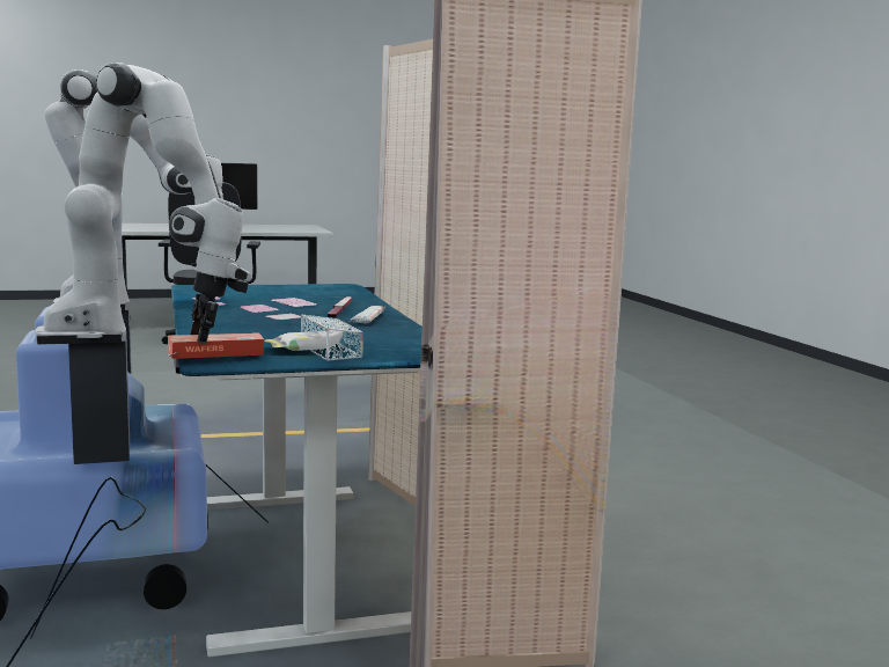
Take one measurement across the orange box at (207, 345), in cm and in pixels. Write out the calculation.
Actual size ≈ 22.5 cm
Edge pixels: (168, 347), (263, 343)
Apparent size = √((263 - 168)² + (347 - 343)²) = 95 px
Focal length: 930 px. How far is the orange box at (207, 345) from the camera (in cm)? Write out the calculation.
Distance = focal length × actual size / apparent size = 930 × 22.5 / 95 = 220.3 cm
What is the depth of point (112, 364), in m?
2.441
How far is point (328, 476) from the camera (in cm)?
245.3
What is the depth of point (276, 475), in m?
3.492
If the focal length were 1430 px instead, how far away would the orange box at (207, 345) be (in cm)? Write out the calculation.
Distance = focal length × actual size / apparent size = 1430 × 22.5 / 95 = 338.7 cm
